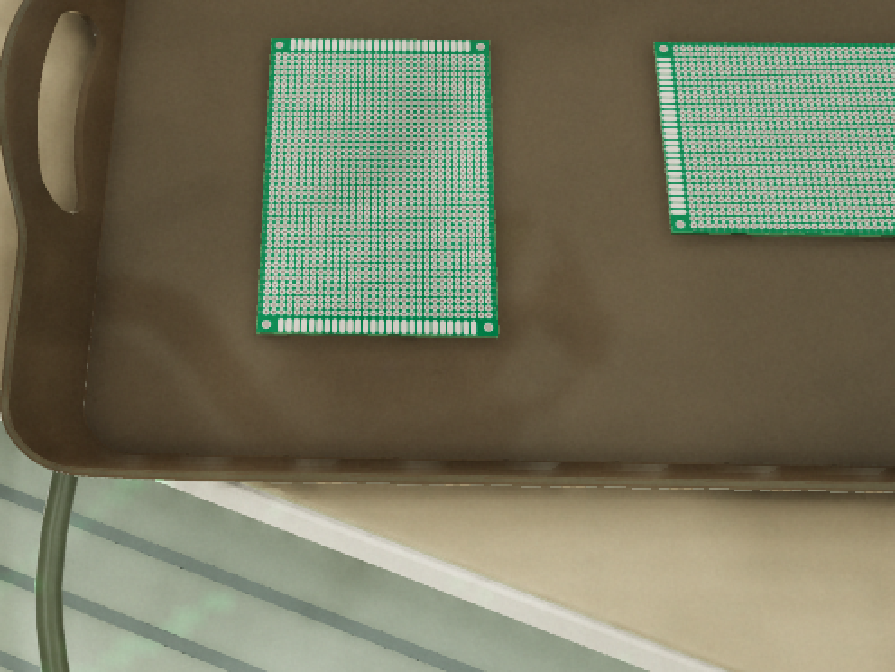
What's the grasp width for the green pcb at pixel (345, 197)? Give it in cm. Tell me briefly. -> Around 8.0 centimeters across.
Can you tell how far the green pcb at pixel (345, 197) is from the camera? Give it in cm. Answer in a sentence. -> That's 58.8 centimeters.
